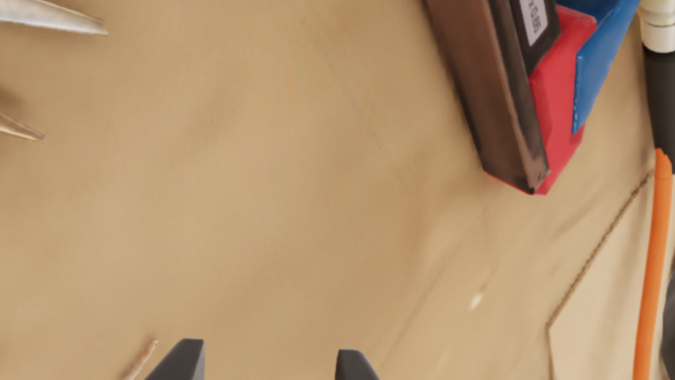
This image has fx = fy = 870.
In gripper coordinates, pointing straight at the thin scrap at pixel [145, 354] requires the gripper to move down.
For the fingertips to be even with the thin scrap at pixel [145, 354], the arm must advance 57 millimetres.
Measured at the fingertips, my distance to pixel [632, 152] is 289 millimetres.
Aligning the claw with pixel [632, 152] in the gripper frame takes 139 millimetres to the right and 93 millimetres down.
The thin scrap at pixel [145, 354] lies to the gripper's left.
